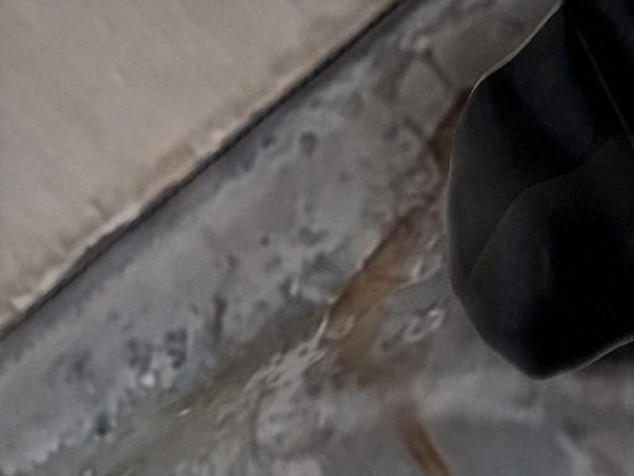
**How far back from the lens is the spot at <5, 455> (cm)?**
Around 35.5 cm

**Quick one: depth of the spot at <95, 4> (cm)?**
Around 31.6 cm

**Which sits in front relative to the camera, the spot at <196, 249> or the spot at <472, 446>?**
The spot at <472, 446>

